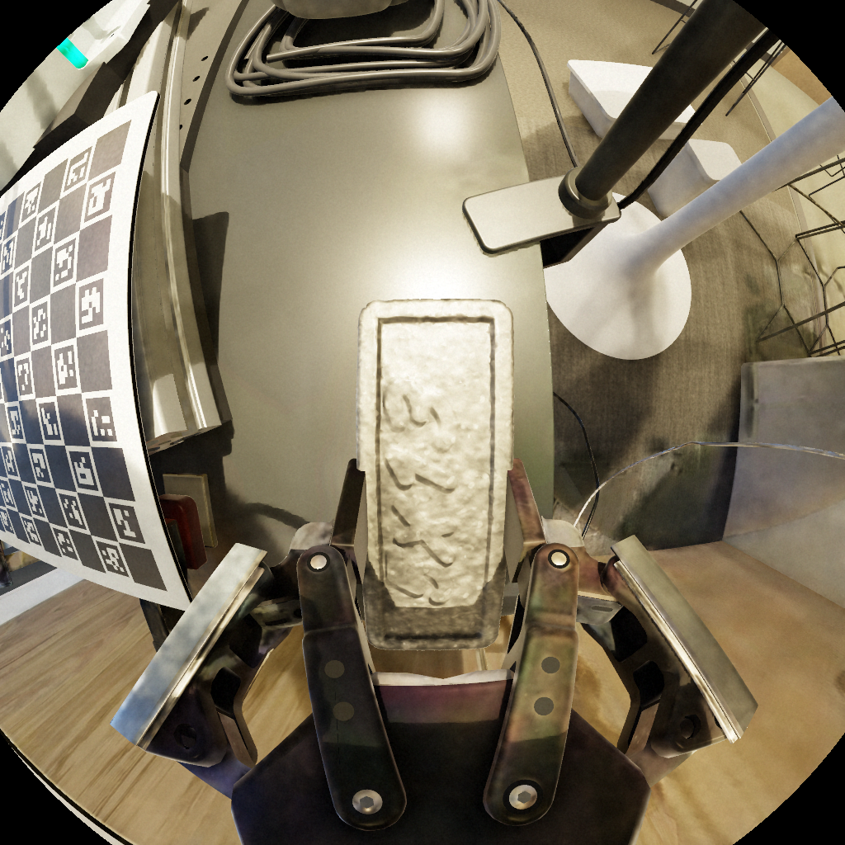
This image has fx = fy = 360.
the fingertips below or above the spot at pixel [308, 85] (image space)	Below
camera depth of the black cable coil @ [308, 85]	127 millimetres
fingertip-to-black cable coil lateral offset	Left: 66 millimetres
